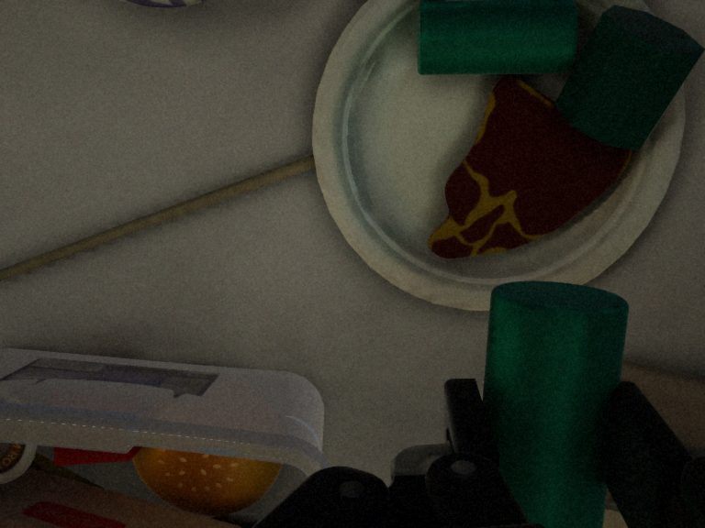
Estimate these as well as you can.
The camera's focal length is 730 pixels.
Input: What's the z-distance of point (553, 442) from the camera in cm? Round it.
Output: 15 cm.
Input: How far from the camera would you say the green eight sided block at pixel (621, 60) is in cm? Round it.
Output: 26 cm.
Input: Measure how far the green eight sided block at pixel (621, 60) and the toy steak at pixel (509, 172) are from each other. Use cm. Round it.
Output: 6 cm.
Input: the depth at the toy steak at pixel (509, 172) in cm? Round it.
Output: 31 cm.
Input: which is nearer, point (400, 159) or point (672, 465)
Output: Point (672, 465).
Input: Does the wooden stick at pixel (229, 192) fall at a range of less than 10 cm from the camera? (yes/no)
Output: No.
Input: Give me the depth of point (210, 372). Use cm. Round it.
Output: 33 cm.
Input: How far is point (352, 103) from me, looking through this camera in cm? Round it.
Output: 31 cm.
